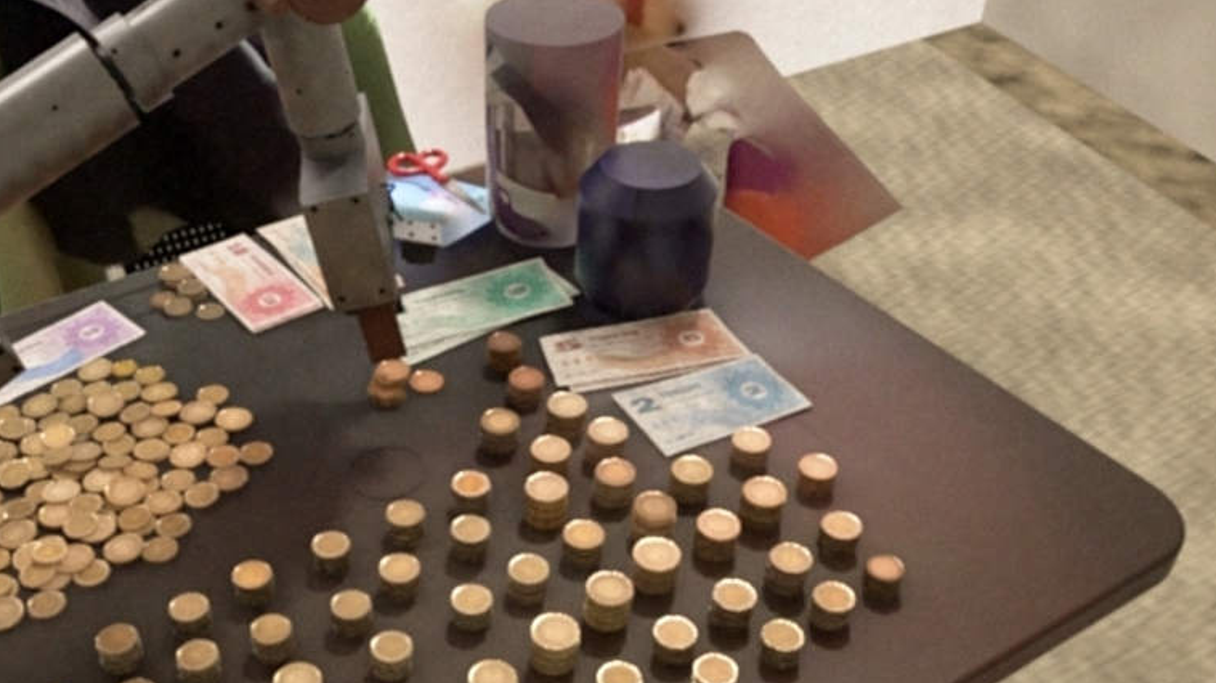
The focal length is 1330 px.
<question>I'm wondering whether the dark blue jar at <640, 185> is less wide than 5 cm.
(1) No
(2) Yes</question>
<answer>1</answer>
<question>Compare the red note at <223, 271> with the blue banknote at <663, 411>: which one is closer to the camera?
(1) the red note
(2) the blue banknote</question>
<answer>2</answer>
